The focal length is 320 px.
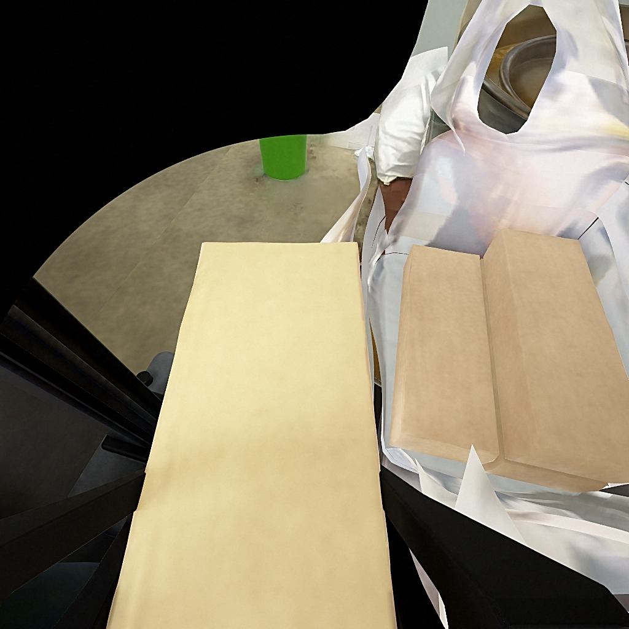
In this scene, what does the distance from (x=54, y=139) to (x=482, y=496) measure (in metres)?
0.12

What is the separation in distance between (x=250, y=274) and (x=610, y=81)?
289 mm

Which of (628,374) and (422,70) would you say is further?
(422,70)

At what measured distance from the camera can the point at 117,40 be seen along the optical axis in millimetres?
18

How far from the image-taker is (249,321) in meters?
0.13

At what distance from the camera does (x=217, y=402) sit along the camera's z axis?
0.12 m

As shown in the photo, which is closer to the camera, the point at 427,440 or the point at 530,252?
the point at 427,440

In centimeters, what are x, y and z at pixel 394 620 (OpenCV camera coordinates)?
(2.1, 8.1, 8.6)

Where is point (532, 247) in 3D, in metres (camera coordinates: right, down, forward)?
(0.213, -0.065, 0.317)

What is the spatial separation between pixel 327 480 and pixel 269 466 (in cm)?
1.9

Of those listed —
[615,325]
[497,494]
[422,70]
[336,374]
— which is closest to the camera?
[336,374]

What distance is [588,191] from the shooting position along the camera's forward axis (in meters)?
0.30

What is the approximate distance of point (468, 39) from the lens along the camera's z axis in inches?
8.80

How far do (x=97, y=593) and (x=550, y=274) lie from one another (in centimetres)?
36.3

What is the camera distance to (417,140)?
4.912ft

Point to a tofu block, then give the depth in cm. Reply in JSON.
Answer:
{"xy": [247, 483], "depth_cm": 10.3}

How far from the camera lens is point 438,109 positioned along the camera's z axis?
0.25 m

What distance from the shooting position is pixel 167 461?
0.347 feet
